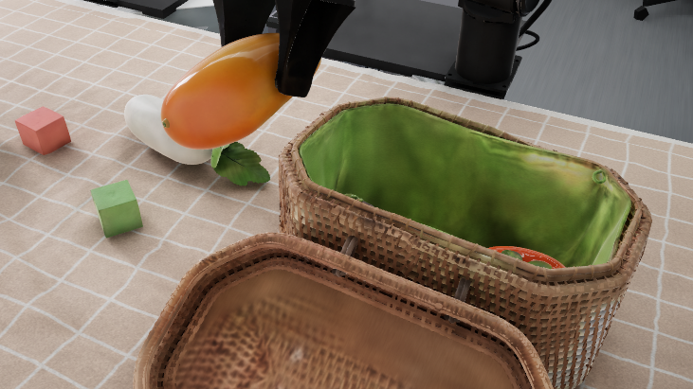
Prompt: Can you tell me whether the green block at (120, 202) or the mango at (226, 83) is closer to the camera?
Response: mango

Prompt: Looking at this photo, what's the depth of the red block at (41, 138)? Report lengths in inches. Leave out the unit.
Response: 27.1

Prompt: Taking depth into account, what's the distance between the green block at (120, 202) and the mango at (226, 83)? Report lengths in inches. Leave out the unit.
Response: 8.8

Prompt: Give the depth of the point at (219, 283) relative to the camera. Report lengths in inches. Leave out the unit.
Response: 19.2

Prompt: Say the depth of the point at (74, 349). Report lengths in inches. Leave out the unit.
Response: 20.1

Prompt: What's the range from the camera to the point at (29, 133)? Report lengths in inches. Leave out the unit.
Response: 27.1

